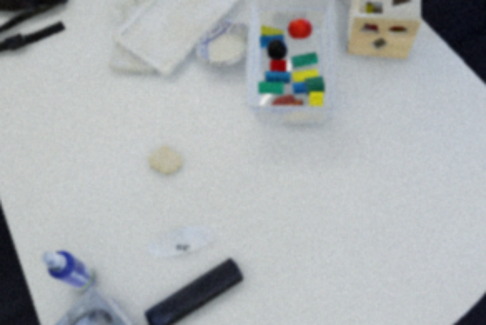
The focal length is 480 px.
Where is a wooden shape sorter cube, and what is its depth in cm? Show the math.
Position in the image: (386, 17)
Opposite edges: (349, 11), (420, 17)
Size in pixels = sqrt((420 - 349)^2 + (17 - 11)^2) = 71 px
Real size: about 16.6 cm
Distance = focal length * real size / size in pixels = 480 * 16.6 / 71 = 112.2 cm
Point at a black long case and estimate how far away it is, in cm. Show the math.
Position in the image: (162, 312)
Opposite edges: (149, 324), (239, 267)
Size in pixels = sqrt((239 - 149)^2 + (324 - 267)^2) = 107 px
Real size: about 20.5 cm
Distance = focal length * real size / size in pixels = 480 * 20.5 / 107 = 92.0 cm
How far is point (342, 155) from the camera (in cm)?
104.7
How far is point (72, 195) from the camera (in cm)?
109.6
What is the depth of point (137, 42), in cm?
125.4
